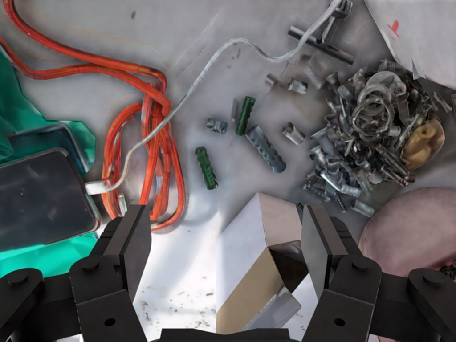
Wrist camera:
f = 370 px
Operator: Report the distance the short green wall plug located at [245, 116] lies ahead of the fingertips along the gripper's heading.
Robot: about 136 millimetres
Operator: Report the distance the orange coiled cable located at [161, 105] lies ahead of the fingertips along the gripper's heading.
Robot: about 137 millimetres
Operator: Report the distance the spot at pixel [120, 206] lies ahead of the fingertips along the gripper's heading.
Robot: about 135 millimetres
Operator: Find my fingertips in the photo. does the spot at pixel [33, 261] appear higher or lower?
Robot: lower
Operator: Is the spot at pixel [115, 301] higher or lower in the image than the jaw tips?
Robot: lower
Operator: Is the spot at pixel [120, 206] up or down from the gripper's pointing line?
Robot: down
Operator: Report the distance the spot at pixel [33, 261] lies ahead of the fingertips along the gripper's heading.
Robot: about 140 millimetres
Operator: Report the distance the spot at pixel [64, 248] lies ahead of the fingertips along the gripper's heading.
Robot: about 145 millimetres
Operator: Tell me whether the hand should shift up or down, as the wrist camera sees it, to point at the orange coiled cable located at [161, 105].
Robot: up
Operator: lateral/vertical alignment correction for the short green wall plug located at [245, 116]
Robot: 14 millimetres right, then 11 millimetres up
